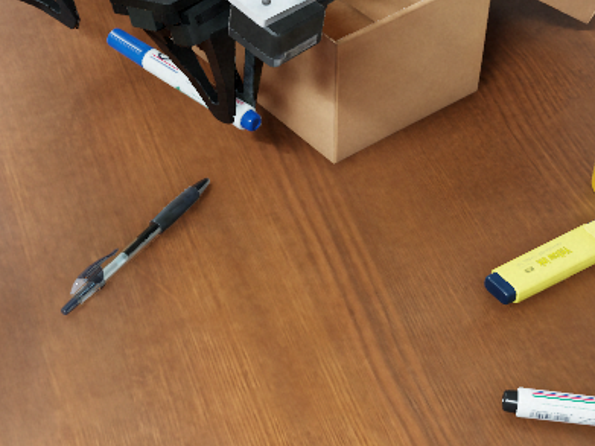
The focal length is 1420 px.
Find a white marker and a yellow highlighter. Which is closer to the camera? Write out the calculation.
White marker: pixel (527, 408), depth ~ 77.9 cm
Yellow highlighter: pixel (539, 265), depth ~ 85.8 cm
Compare the depths: 77.9 < 85.8
Answer: white marker
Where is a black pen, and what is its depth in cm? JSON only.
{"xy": [89, 285], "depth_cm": 86.7}
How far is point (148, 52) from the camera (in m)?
0.953
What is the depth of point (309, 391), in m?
0.810
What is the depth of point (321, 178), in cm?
94.6
